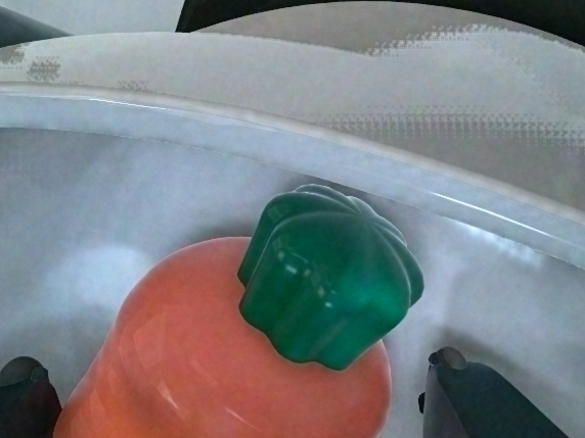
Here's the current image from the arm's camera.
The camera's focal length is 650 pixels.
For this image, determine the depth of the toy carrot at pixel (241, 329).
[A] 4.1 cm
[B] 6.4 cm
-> B
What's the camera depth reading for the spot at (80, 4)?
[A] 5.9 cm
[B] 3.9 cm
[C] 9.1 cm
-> C
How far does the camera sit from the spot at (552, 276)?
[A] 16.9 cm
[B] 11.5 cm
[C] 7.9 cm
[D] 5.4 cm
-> C
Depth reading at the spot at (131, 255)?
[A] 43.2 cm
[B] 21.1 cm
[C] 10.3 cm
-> C
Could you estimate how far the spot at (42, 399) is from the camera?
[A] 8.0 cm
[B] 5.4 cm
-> A
